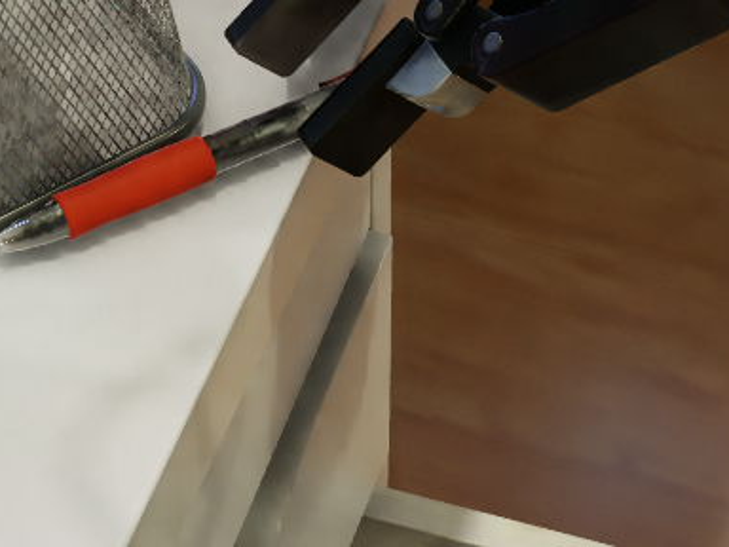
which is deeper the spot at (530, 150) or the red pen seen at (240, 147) spot at (530, 150)
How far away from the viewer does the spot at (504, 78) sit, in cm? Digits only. 84.1
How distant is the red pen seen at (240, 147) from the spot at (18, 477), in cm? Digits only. 10.2
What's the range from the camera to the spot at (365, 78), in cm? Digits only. 86.3
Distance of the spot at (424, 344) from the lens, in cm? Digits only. 181.2
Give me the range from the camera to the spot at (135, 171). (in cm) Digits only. 88.9
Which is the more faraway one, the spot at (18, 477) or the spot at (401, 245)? spot at (401, 245)
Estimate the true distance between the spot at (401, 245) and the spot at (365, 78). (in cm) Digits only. 98.9
